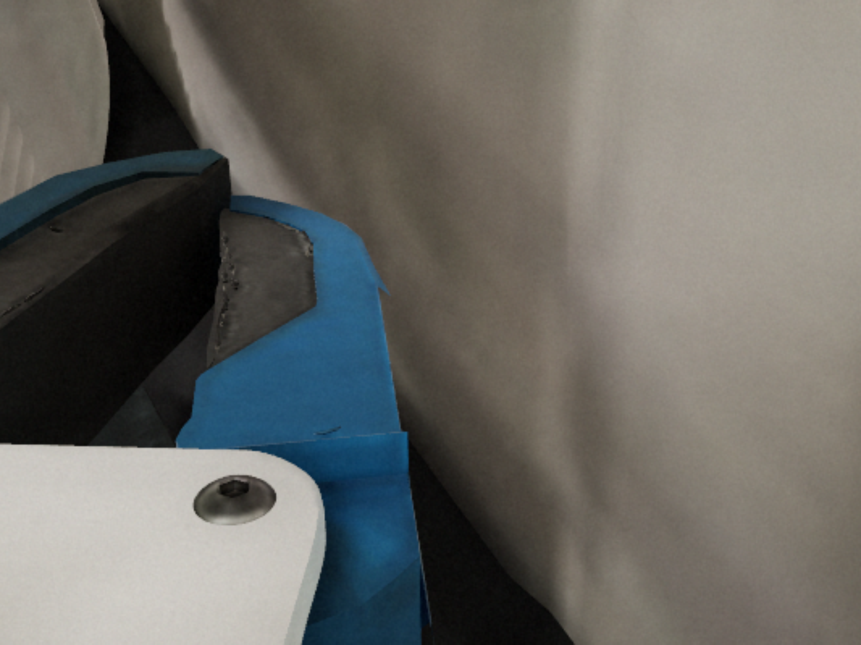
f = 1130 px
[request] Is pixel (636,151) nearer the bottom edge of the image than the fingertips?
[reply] nope
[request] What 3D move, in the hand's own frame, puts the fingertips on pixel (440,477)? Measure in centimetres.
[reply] right by 0.9, down by 20.8, forward by 18.9
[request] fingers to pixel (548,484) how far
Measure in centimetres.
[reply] 17.2
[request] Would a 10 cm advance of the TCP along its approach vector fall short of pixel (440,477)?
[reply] yep
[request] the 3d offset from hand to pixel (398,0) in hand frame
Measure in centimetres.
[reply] right by 1.5, up by 1.6, forward by 9.4
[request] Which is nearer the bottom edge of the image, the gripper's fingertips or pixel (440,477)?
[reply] pixel (440,477)
